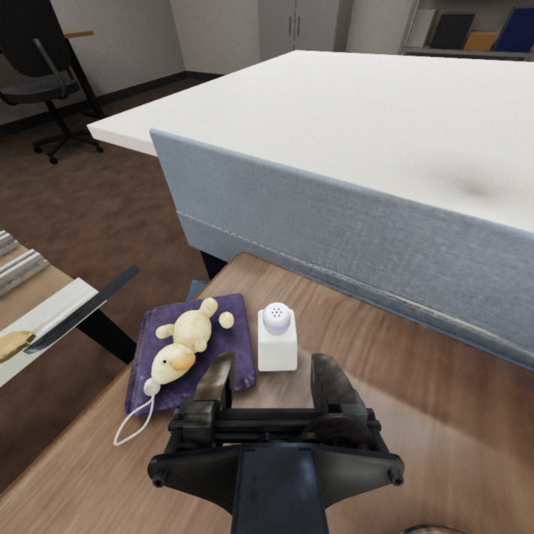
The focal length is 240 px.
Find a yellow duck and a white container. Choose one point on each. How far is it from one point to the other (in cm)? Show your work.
Yellow duck: at (178, 358), depth ≈ 18.7 cm
White container: at (269, 326), depth ≈ 17.0 cm
Gap in the image plane ≈ 7.7 cm
Depth gap = 18.7 − 17.0 = 1.7 cm
Straight-line distance = √(gap in the image plane² + depth gap²) = √(7.7² + 1.7²) = 7.9 cm
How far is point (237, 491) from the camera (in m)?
0.08
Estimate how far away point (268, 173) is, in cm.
22.9
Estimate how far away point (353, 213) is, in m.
0.21
